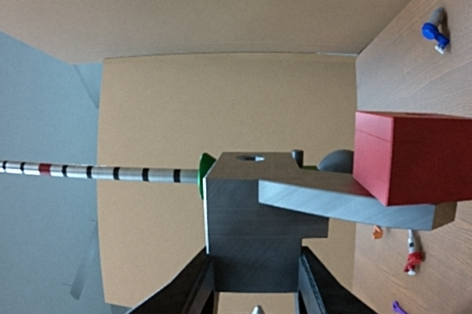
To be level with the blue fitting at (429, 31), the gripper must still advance 14 inches.
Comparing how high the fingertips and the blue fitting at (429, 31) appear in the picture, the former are lower.
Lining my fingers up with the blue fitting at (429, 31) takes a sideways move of 9 inches right.
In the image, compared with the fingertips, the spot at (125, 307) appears lower.
